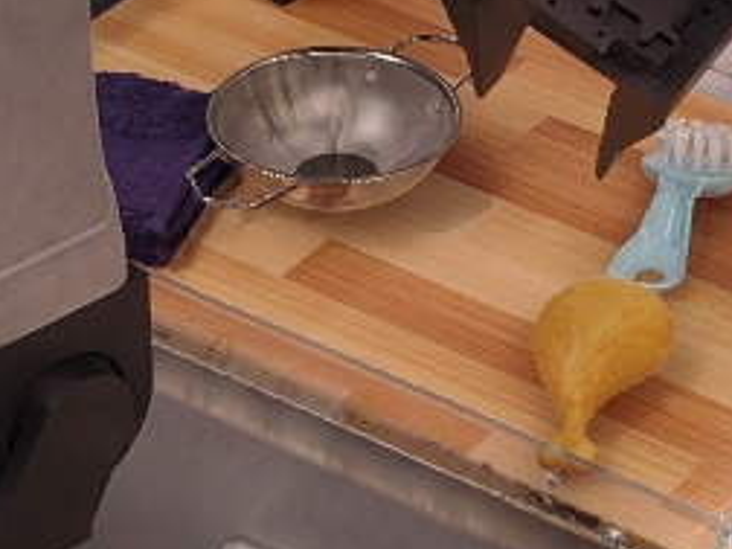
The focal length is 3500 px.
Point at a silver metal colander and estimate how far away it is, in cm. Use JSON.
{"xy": [315, 100], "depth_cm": 135.7}
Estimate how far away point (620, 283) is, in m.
1.226
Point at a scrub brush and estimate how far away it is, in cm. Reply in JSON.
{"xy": [657, 245], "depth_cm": 129.4}
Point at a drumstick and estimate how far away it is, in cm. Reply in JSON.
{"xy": [608, 329], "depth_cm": 120.9}
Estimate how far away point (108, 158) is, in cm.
131.8
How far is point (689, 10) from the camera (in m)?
1.191
